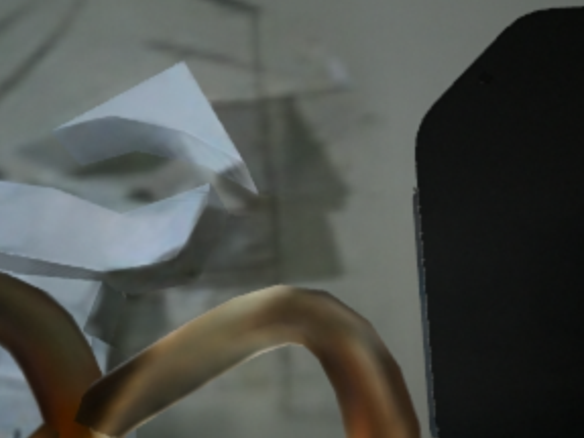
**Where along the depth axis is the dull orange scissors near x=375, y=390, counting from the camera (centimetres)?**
About 10.9 centimetres.

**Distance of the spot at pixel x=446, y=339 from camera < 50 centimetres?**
No.

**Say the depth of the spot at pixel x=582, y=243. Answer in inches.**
About 29.3 inches.

